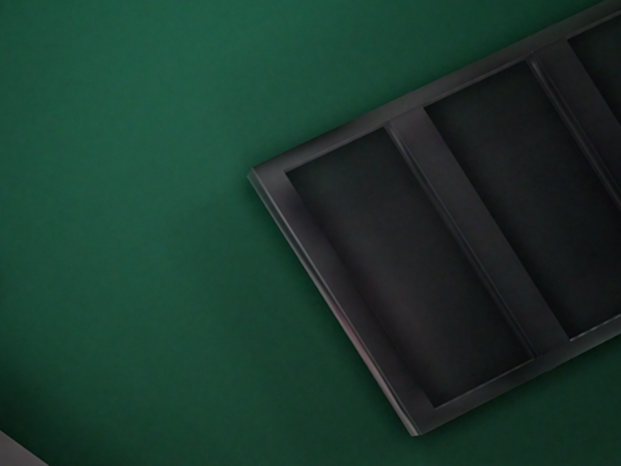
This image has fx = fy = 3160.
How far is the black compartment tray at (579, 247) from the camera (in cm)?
108.8
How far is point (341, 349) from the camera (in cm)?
112.0
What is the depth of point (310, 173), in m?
1.116
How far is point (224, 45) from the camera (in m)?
1.131
